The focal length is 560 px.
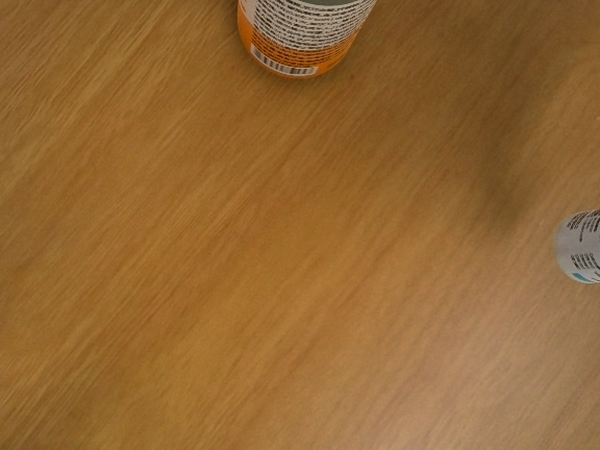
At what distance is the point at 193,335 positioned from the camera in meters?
0.240

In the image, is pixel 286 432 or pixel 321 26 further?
pixel 286 432

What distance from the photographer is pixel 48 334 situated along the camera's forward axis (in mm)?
232

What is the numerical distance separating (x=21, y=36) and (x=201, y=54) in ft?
0.254

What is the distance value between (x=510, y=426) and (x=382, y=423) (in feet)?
0.194

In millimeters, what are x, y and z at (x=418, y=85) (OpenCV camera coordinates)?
(54, -64, 260)

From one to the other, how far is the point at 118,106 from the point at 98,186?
3.6cm

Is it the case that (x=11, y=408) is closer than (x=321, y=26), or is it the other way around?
(x=321, y=26)

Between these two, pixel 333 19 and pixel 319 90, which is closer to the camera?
pixel 333 19

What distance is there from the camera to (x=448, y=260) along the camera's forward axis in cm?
25.7

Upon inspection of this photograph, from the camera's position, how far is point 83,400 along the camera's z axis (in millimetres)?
233

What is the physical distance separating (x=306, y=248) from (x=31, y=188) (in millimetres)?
121

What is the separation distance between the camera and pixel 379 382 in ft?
0.819

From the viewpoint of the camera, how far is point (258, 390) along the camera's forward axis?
24.3 cm

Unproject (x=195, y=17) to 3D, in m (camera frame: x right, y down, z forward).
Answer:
(-0.047, -0.093, 0.248)

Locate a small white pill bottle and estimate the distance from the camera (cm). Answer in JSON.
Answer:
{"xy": [584, 248], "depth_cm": 20.1}

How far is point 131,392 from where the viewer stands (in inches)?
9.27

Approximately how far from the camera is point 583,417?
261 mm
